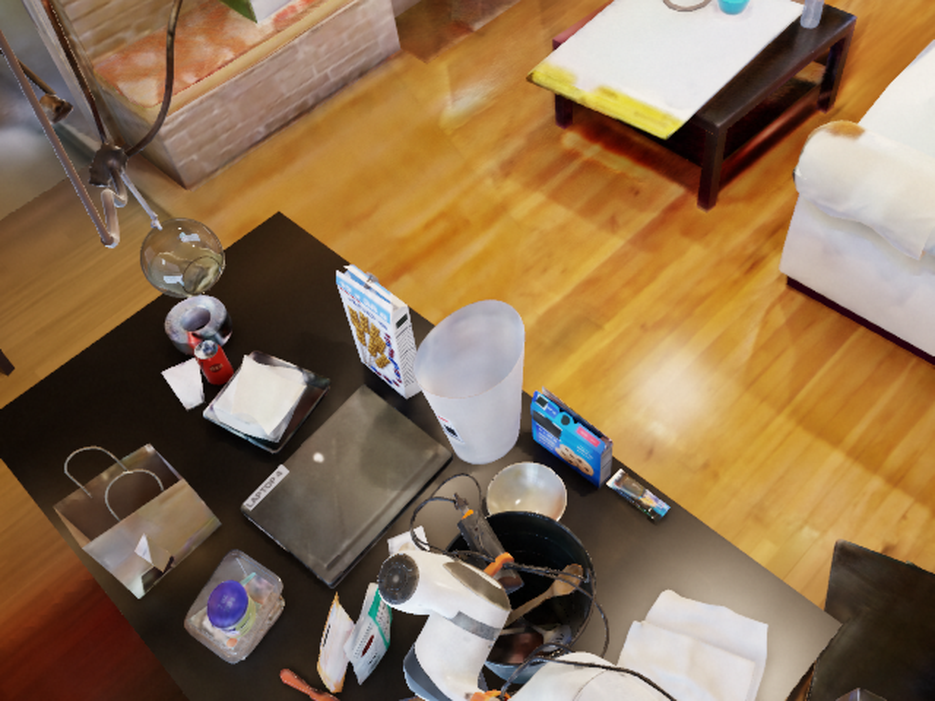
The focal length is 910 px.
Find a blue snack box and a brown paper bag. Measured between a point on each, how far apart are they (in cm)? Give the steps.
Blue snack box: at (574, 434), depth ≈ 184.5 cm
Brown paper bag: at (149, 511), depth ≈ 173.8 cm
Offset across the image ≈ 83.6 cm
Depth offset = 184.5 - 173.8 = 10.7 cm
Straight-line distance = √(offset across the image² + depth offset²) = √(83.6² + 10.7²) = 84.3 cm
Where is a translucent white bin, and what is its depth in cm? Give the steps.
Pixel: (472, 414)
Opposite edges: (416, 381), (522, 381)
Size in the image = 522 - 416 = 106 px
Physical size ≈ 21.3 cm
Distance from the camera = focal length × physical size / size in the image = 910 × 21.3 / 106 = 182.9 cm
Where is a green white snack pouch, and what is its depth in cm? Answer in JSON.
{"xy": [371, 630], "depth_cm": 164.4}
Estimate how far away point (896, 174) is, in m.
2.537
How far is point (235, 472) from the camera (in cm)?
205.3
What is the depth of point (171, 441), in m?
2.124
